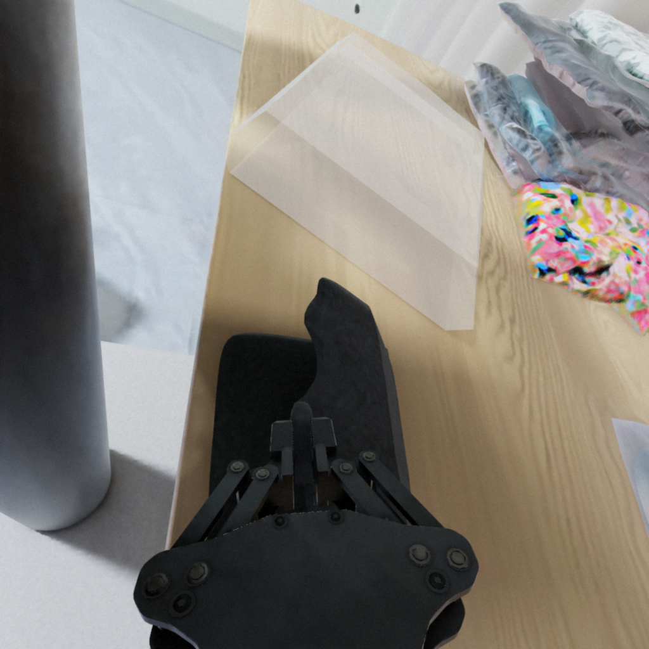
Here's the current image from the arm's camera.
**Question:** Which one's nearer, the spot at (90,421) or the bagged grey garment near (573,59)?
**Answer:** The spot at (90,421)

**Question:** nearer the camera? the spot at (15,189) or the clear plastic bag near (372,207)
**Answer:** The spot at (15,189)

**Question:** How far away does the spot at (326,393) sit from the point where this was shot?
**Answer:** 204 mm

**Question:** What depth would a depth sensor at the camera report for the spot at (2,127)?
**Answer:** 99 mm

